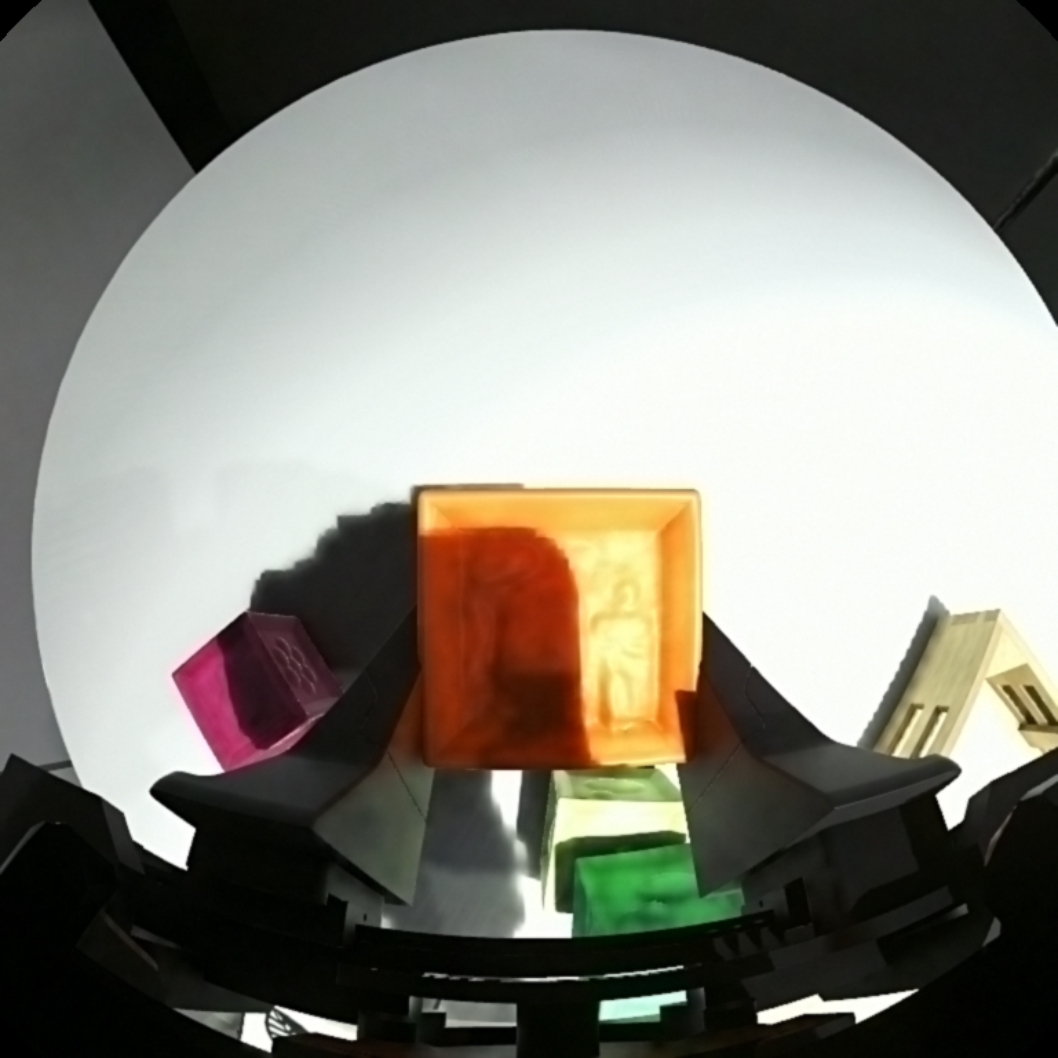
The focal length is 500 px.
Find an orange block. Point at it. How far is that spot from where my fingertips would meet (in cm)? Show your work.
Where the fingertips would meet: at (546, 592), depth ≈ 12.0 cm
Orange block: at (509, 580), depth ≈ 9.3 cm
Ahead = object depth - fingertip depth = 9.3 - 12.0 = -2.7 cm
Right of the fingertips ≈ -0.8 cm
Down from the fingertips ≈ -0.6 cm
Total distance = √(ahead² + right² + down²) = √((-2.7)² + (-0.8)² + (-0.6)²) = 2.9 cm
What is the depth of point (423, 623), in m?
0.089
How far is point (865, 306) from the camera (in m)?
0.279
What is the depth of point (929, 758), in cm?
5.1
